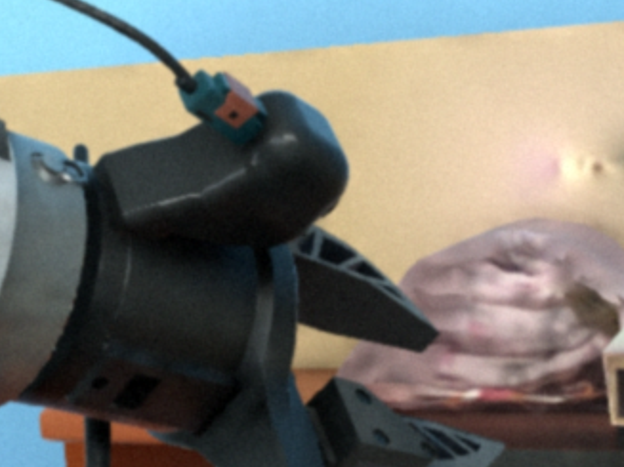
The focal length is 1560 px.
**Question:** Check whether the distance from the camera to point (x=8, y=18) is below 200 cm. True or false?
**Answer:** True.

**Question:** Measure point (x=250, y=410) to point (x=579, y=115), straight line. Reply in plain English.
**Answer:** 43.4 cm or so.

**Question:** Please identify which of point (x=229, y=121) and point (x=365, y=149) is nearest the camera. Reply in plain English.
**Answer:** Closer: point (x=229, y=121)

